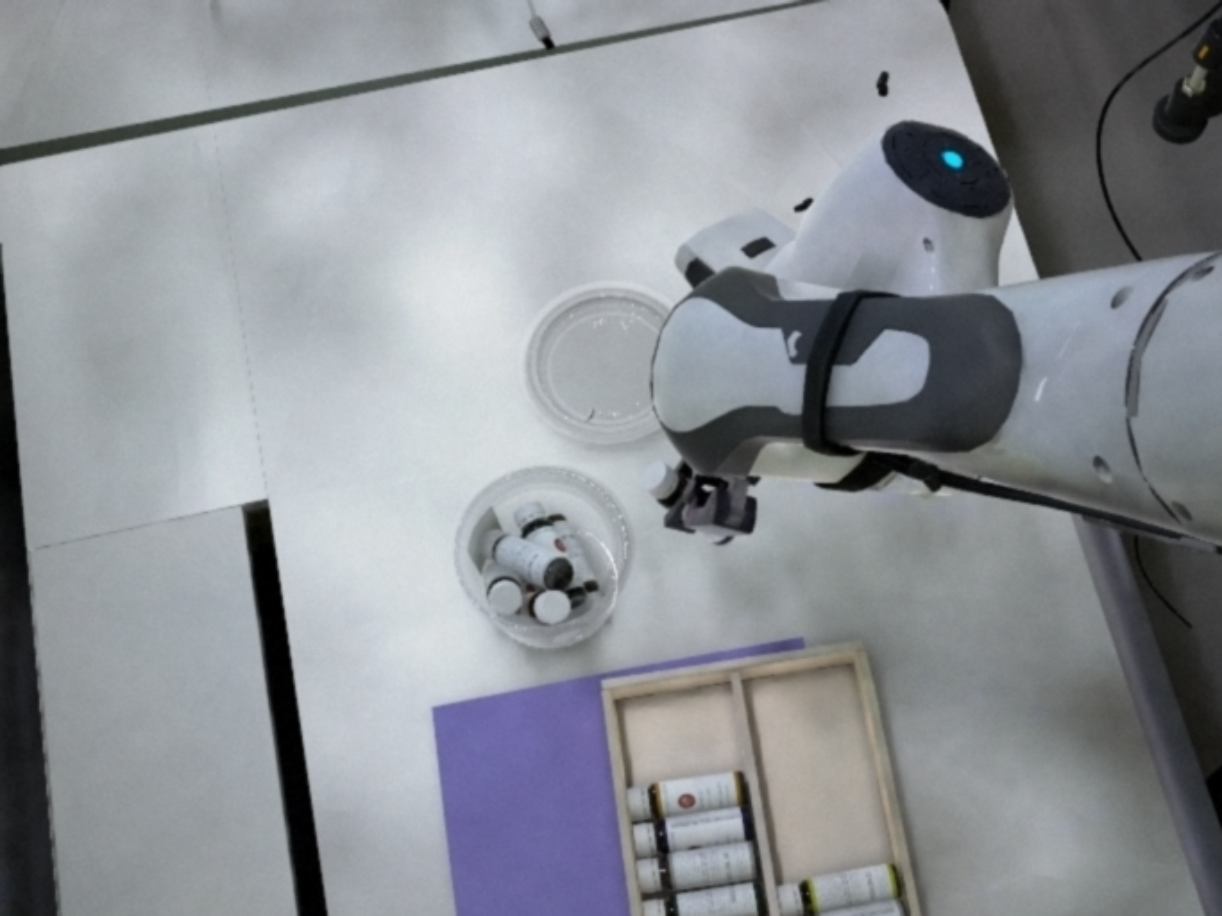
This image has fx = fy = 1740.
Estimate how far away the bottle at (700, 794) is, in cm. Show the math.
Actual size ≈ 6.4 cm
Edge pixels: (649, 801), (745, 788)
Size in the image = sqrt((745 - 649)^2 + (801 - 788)^2) = 97 px
Depth = focal length * actual size / size in the image = 1740 * 6.4 / 97 = 114.8 cm
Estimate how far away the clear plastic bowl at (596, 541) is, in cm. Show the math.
Actual size ≈ 12.5 cm
Edge pixels: (509, 638), (571, 467)
Size in the image = sqrt((571 - 509)^2 + (638 - 467)^2) = 182 px
Depth = focal length * actual size / size in the image = 1740 * 12.5 / 182 = 119.5 cm
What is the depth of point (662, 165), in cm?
135.7
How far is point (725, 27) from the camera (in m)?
1.405
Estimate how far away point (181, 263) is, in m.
1.334
